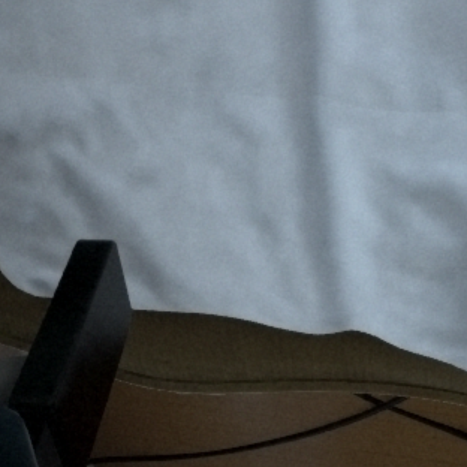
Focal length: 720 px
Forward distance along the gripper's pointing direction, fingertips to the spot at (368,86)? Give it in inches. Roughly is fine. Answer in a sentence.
Along the gripper's pointing direction, the spot at (368,86) lies ahead of the fingertips by 2 inches.
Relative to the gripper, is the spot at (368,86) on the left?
No.
